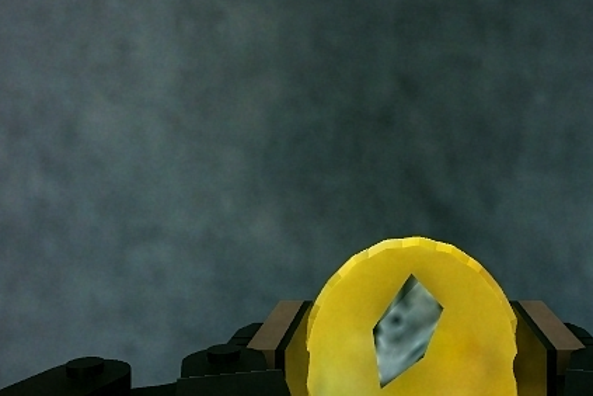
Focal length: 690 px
The small silvery grey scrap lies roughly 1 cm from the fingertips.
